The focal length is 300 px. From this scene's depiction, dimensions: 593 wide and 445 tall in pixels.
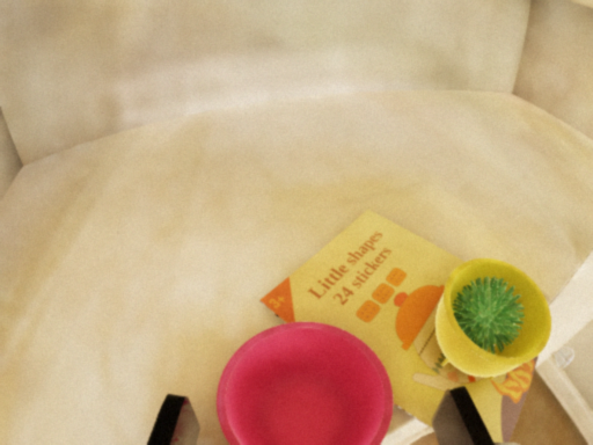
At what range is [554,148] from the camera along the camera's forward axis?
34.6 cm

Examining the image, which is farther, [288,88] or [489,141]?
[288,88]

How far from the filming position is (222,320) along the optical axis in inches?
5.72

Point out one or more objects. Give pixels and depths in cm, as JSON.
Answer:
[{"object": "green spiky ball", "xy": [482, 318], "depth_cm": 11.2}]

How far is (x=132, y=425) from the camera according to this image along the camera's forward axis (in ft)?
0.322

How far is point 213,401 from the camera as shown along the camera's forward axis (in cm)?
11.2

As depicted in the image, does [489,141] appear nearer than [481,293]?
No

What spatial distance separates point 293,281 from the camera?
0.533 ft

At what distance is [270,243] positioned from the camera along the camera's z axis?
18.8 cm

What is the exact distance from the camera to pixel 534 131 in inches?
15.50

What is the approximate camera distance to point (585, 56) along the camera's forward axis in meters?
0.371

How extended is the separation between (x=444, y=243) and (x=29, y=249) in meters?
0.320

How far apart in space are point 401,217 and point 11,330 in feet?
0.936

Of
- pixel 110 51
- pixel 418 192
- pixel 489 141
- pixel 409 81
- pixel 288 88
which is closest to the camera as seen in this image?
pixel 418 192

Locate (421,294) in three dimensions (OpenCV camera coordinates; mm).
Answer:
(69, 40, 154)

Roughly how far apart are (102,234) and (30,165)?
25.3cm

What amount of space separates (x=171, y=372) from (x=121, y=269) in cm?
8.2

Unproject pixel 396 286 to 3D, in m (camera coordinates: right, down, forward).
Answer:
(0.056, 0.036, 0.159)
